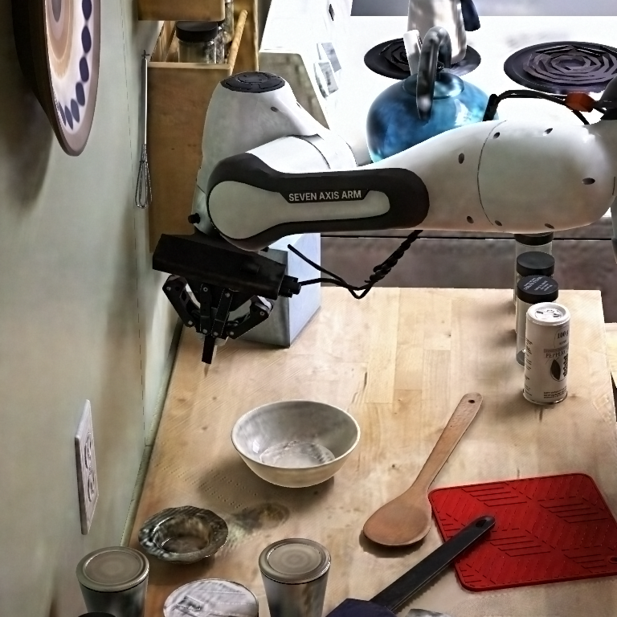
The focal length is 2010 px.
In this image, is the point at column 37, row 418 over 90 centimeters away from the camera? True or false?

True.

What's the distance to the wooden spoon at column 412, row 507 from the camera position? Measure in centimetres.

Around 218 centimeters.

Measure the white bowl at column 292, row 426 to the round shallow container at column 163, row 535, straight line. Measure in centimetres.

Around 23 centimeters.

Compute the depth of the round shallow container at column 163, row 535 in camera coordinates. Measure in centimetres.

Around 214 centimeters.

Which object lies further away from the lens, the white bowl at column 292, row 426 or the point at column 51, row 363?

The white bowl at column 292, row 426.

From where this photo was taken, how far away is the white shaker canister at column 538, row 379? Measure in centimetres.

Around 235 centimeters.

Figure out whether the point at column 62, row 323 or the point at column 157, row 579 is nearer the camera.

The point at column 62, row 323.

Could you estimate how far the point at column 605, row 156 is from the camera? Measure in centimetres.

Around 188 centimeters.

